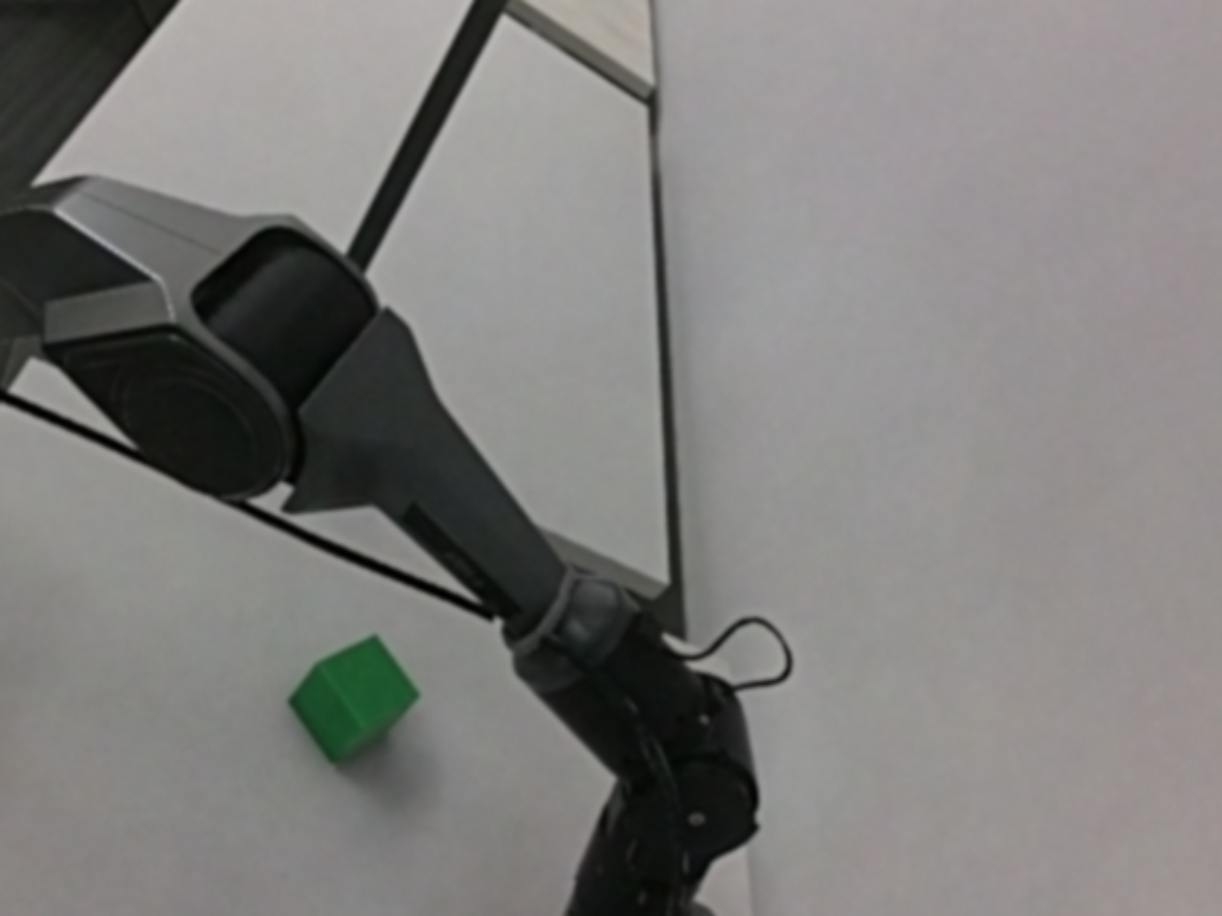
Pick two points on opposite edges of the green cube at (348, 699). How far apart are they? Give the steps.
Real size ≈ 6.9 cm
Opposite edges: (306, 729), (397, 665)
Size in the image = √((397 - 306)² + (729 - 665)²) = 111 px
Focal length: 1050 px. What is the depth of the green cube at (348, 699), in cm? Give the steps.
Depth = focal length × real size / size in the image = 1050 × 6.9 / 111 = 65.3 cm
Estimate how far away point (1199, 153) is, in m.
0.686
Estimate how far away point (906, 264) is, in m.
0.939
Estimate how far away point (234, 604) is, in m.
0.686
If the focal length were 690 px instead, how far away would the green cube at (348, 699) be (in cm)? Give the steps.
Depth = focal length × real size / size in the image = 690 × 6.9 / 111 = 42.9 cm
